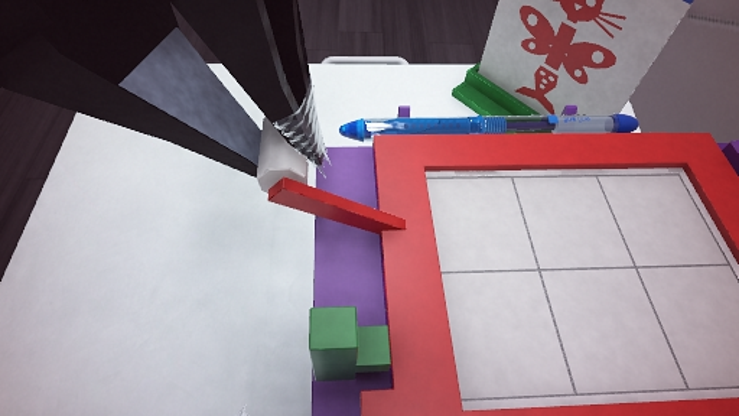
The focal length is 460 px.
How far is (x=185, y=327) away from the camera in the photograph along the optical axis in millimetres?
274

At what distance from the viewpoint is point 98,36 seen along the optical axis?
4.85 inches

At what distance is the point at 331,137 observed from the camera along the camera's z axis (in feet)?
1.207

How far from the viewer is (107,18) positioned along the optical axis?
128 millimetres

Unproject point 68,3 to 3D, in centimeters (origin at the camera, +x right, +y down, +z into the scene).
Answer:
(-7.8, -5.3, 11.8)

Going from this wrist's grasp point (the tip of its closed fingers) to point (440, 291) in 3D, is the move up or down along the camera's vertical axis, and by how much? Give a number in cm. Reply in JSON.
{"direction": "up", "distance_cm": 2.4}

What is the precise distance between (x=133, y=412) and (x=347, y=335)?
0.189m

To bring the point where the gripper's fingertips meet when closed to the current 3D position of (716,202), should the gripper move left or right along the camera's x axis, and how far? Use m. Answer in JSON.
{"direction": "right", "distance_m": 0.152}

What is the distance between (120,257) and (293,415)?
0.154m

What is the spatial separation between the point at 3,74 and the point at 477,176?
159mm

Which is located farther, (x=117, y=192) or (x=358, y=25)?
(x=358, y=25)

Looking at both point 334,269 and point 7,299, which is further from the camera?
point 7,299

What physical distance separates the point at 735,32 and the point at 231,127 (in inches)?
33.89

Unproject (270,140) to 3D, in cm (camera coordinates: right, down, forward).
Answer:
(-3.3, -2.2, 15.3)

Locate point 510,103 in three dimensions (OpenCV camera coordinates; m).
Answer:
(0.116, -0.086, 0.376)

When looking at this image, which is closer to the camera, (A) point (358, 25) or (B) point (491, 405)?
(B) point (491, 405)

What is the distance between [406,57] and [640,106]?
75.5 centimetres

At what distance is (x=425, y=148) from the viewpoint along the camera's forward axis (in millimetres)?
194

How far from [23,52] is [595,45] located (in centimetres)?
31.0

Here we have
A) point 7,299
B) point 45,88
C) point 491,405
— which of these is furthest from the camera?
point 7,299

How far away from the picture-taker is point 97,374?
0.256 m

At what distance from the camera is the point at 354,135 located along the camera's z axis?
0.737 ft

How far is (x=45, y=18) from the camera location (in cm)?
11.2

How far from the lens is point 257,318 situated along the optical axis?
0.279 m

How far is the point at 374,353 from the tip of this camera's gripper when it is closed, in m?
0.041

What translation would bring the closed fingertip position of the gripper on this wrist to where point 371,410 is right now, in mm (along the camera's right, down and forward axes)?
(13, 7, 35)

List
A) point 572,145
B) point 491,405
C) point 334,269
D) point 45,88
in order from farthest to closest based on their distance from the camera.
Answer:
point 572,145
point 334,269
point 491,405
point 45,88
